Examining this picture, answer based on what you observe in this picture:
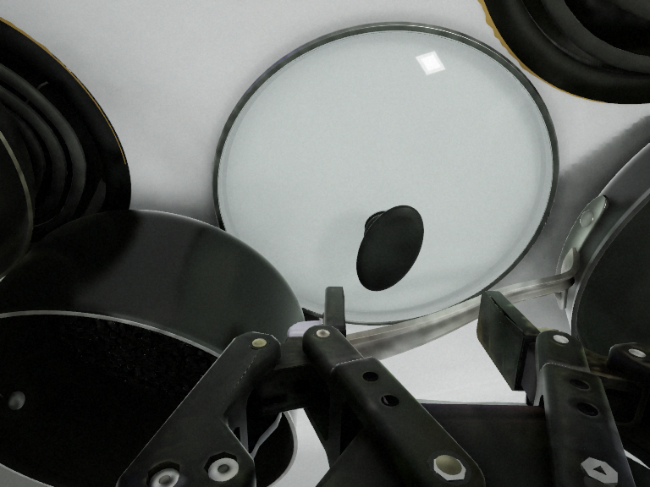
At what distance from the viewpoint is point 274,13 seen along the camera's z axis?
0.22 meters

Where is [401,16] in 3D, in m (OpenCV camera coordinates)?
(0.042, -0.123, 0.221)

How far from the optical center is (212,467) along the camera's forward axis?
0.07m

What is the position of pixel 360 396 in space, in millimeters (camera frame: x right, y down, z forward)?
(8, 33, 88)

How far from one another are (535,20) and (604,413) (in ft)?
0.73

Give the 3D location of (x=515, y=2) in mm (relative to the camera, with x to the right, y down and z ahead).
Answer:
(100, -126, 213)

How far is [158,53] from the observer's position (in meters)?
0.24

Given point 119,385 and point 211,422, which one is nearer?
point 211,422

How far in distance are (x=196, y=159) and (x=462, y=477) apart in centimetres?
25.4

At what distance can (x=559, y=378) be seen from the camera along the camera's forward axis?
9.4cm

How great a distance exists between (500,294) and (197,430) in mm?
122

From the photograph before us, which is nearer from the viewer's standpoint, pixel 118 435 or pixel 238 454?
pixel 238 454

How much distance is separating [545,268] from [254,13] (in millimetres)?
277

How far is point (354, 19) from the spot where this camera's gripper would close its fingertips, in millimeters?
158

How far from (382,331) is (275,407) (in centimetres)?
10.6

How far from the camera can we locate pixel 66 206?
0.29m

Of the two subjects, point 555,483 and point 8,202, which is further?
point 8,202

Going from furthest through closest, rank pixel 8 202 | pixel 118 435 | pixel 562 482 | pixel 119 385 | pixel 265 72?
pixel 119 385
pixel 118 435
pixel 8 202
pixel 265 72
pixel 562 482

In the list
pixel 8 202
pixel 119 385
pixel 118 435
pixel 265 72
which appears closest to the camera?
pixel 265 72

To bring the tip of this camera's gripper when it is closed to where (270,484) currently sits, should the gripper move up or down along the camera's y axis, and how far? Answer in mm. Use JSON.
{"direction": "down", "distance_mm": 149}

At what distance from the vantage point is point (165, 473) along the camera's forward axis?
7.2 centimetres

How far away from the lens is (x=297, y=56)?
0.22m

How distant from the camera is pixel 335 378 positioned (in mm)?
99

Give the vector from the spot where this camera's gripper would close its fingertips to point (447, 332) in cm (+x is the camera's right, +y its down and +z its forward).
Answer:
(3.4, 2.5, 6.0)

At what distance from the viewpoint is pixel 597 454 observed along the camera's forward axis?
2.88 inches

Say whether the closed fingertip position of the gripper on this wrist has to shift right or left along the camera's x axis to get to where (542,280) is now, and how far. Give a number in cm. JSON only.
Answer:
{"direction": "right", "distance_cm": 9.4}

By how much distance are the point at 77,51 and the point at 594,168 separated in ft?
1.09
